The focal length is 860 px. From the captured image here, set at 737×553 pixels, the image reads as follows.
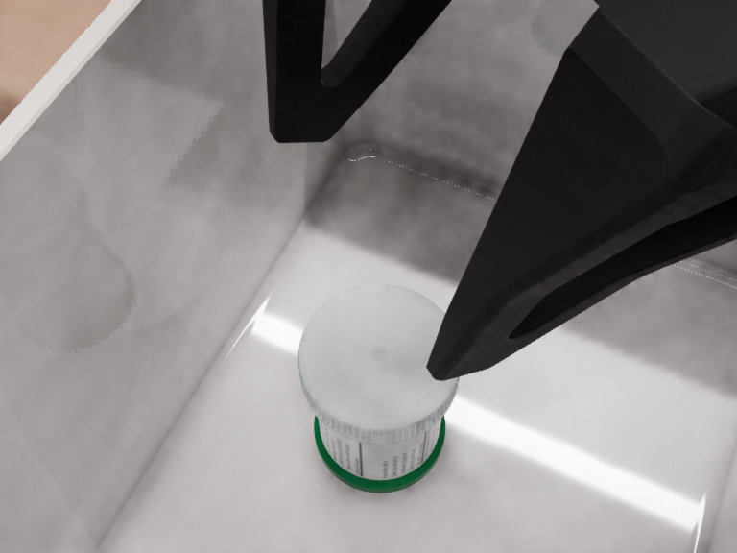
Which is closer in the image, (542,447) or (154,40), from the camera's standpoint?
(154,40)

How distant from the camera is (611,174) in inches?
3.53

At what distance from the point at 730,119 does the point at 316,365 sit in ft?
0.479

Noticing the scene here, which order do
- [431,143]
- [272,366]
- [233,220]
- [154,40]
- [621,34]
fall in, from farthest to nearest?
[431,143], [272,366], [233,220], [154,40], [621,34]

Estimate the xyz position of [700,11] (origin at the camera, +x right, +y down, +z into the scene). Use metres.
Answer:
(0.031, -0.024, 0.080)

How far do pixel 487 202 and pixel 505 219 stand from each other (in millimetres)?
195

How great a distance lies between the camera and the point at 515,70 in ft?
0.850

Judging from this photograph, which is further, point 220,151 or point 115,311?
point 220,151

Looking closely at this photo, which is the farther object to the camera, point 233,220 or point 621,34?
point 233,220

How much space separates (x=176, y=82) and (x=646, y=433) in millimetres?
168

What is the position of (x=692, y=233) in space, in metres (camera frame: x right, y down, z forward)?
(0.049, -0.007, 0.131)

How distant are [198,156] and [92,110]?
0.047 metres

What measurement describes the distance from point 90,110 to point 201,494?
4.89 inches

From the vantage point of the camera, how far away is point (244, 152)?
0.240m

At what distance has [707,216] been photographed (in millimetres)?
130

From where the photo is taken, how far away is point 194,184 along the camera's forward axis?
0.724 feet

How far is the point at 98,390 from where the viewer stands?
0.695ft

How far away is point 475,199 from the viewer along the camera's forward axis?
11.96 inches

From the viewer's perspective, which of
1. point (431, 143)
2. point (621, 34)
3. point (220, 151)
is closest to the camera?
point (621, 34)

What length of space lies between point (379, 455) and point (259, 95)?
0.103 m

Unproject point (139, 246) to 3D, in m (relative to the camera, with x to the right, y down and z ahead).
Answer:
(-0.055, -0.007, 0.207)

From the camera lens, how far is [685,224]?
13.2 centimetres

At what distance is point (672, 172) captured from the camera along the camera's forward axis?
0.082 metres
